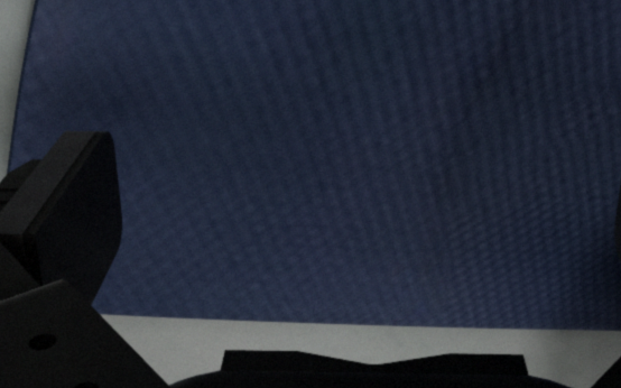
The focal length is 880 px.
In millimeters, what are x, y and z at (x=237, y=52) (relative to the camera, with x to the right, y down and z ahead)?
(-20, -39, 243)

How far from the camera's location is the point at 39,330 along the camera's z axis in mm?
85

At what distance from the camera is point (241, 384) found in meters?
0.087

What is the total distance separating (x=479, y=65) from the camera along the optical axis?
274 millimetres

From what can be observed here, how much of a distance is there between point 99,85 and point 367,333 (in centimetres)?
16.8

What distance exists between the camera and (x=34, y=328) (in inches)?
3.36

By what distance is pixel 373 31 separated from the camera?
25.3 cm

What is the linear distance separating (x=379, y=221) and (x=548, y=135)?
6.7 centimetres

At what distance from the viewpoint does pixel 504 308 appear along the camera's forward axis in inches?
14.42

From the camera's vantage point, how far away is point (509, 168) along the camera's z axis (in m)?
0.310

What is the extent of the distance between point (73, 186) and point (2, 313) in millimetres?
43

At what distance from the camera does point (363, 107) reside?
27.0cm

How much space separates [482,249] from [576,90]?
74 millimetres

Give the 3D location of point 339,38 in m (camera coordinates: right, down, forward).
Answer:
(0.008, -0.045, 0.251)

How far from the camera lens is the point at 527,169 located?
12.35 inches

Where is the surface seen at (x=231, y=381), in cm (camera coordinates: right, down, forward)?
(-0.8, 1.8, 8.7)
